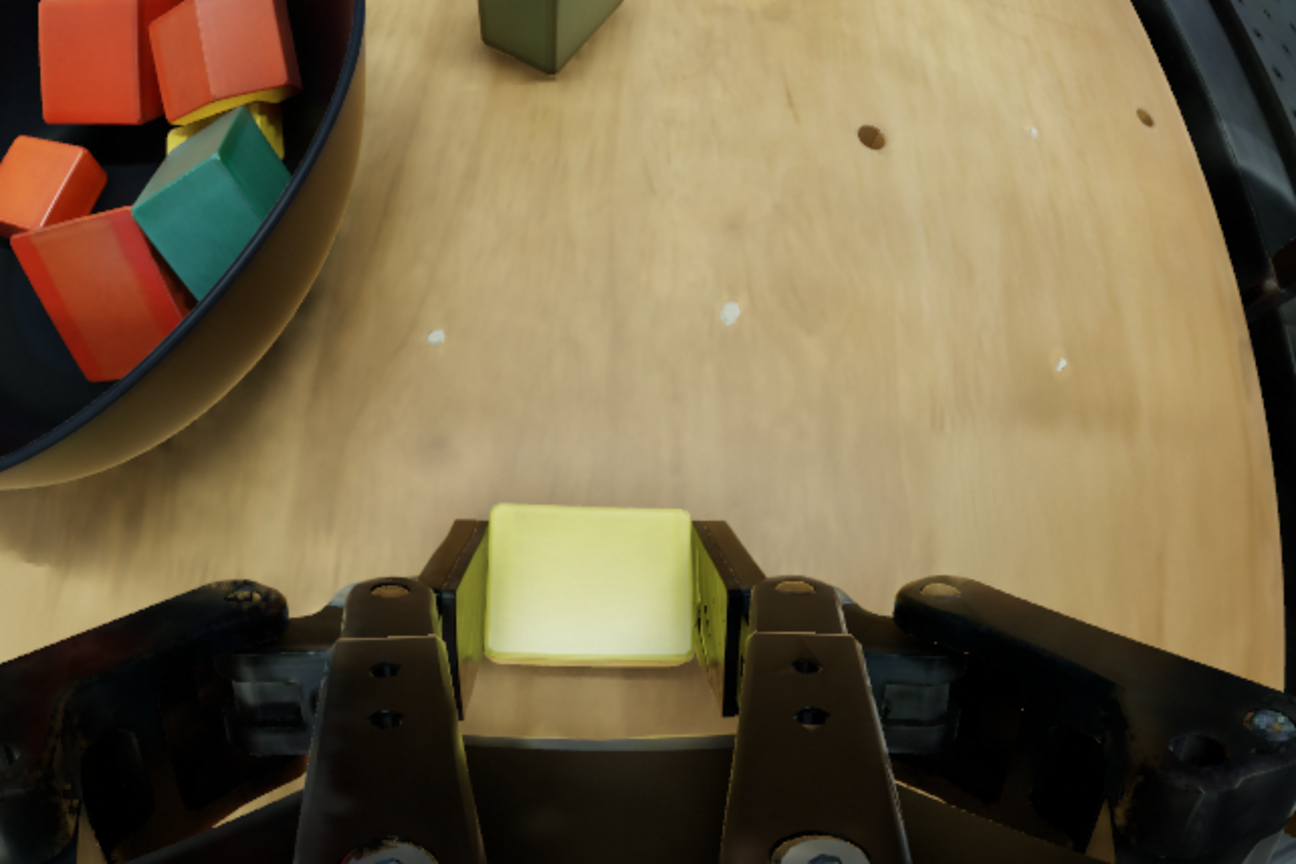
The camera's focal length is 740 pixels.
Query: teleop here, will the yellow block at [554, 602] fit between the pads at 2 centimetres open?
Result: No.
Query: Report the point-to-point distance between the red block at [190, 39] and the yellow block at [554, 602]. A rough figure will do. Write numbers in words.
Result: Fifteen centimetres.
